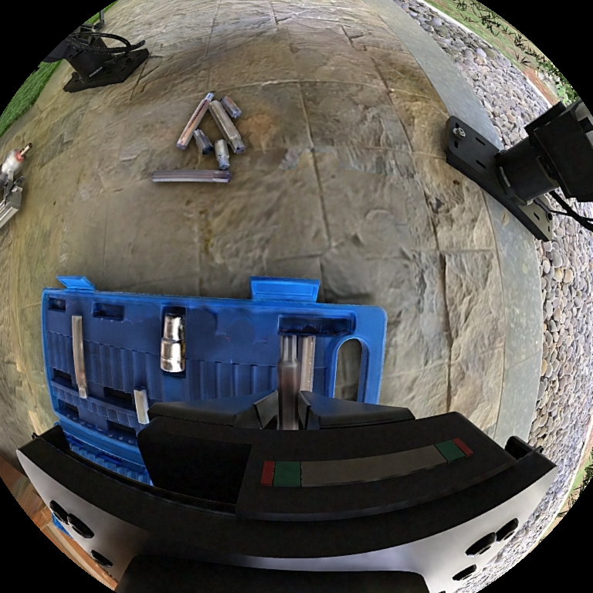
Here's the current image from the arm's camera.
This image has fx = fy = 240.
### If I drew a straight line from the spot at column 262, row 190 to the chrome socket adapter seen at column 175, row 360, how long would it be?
145 millimeters

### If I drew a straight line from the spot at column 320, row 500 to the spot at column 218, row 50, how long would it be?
404 millimeters

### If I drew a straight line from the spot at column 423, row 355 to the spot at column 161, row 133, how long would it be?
326 millimeters

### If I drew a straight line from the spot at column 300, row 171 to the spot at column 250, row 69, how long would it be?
164 millimeters

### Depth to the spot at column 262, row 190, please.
179 millimeters

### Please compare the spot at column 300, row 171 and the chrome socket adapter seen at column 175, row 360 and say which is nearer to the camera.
The chrome socket adapter seen at column 175, row 360

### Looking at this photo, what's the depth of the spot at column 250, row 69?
182 millimeters

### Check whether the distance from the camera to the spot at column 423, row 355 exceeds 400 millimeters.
Nope

